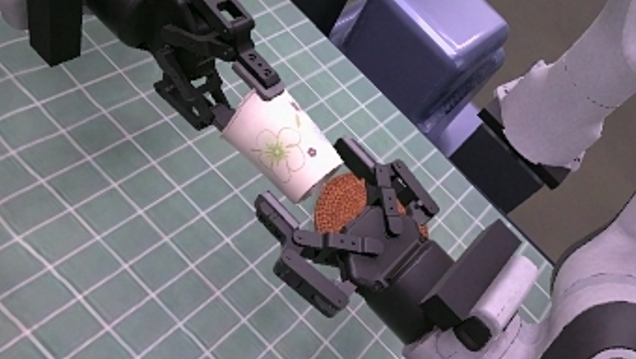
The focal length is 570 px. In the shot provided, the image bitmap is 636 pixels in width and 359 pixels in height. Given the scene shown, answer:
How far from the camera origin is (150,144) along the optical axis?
665 millimetres

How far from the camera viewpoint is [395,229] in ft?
1.47

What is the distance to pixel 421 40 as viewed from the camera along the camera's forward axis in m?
0.92

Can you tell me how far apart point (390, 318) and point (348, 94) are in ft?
1.46

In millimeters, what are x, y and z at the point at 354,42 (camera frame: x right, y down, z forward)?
(69, -243, 1016)

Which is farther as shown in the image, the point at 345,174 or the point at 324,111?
the point at 324,111

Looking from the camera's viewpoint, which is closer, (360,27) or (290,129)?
(290,129)

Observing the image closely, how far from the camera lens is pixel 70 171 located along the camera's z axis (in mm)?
620

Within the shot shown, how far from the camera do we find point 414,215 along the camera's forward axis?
478 millimetres

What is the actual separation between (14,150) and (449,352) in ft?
1.53

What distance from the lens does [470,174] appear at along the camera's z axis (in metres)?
0.94

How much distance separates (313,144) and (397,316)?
0.476ft

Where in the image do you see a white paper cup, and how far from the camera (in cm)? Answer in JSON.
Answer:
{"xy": [287, 157], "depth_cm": 44.0}

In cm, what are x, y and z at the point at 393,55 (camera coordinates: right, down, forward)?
(13.3, -21.2, 97.0)

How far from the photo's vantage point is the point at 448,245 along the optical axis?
73.2 cm

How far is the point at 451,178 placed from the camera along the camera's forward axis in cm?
79.5

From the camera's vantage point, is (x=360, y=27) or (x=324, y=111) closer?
(x=324, y=111)

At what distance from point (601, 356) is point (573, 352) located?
1.8cm
